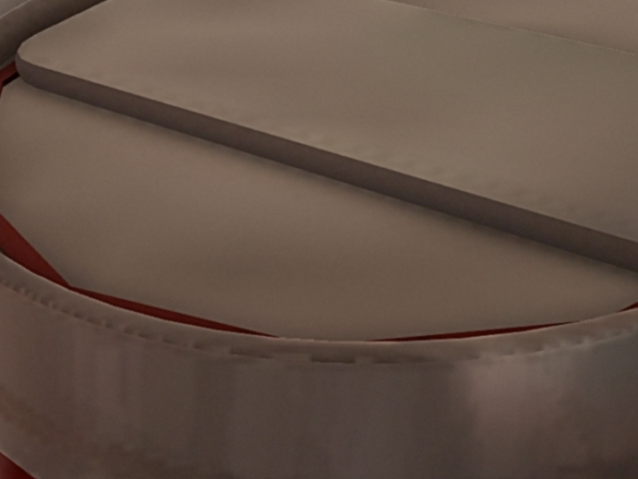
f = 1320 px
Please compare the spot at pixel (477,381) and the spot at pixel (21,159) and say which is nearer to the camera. spot at pixel (477,381)
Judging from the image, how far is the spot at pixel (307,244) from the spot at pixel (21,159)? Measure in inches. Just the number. 0.9
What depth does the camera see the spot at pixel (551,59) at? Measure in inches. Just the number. 3.5
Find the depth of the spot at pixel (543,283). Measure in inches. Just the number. 2.8
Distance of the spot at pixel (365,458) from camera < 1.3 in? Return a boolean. False
